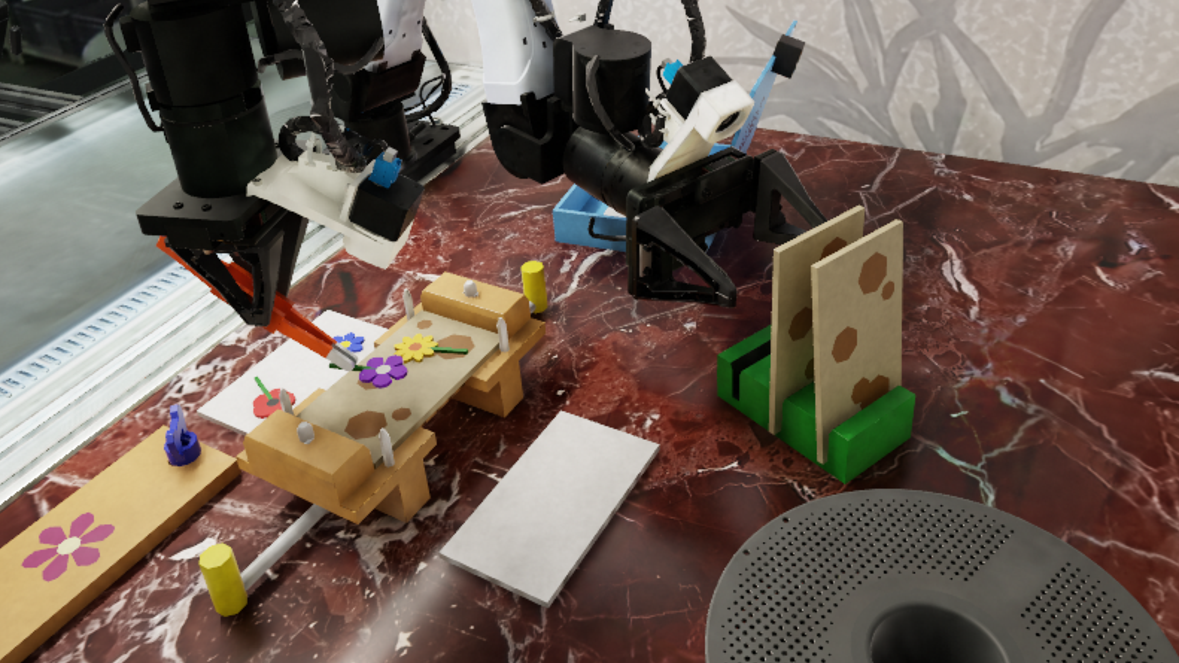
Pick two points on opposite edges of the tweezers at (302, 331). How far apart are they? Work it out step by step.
Real size ≈ 6.1 cm
Edge pixels: (272, 311), (354, 365)
Apparent size = √((354 − 272)² + (365 − 311)²) = 98 px
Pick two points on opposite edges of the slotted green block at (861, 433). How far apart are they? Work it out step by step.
Real size ≈ 8.3 cm
Edge pixels: (781, 428), (910, 437)
Apparent size = √((910 − 781)² + (437 − 428)²) = 129 px
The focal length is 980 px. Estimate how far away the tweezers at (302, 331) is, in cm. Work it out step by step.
Distance = focal length × real size / apparent size = 980 × 6.1 / 98 = 61.0 cm
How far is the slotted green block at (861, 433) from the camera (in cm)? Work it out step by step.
Distance = focal length × real size / apparent size = 980 × 8.3 / 129 = 63.1 cm
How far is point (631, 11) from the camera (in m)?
1.17
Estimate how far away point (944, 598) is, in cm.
45.0
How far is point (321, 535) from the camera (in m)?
0.60
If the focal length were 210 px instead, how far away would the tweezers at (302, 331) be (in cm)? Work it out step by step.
Distance = focal length × real size / apparent size = 210 × 6.1 / 98 = 13.1 cm
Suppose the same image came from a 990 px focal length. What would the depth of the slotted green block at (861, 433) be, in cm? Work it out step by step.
Distance = focal length × real size / apparent size = 990 × 8.3 / 129 = 63.7 cm
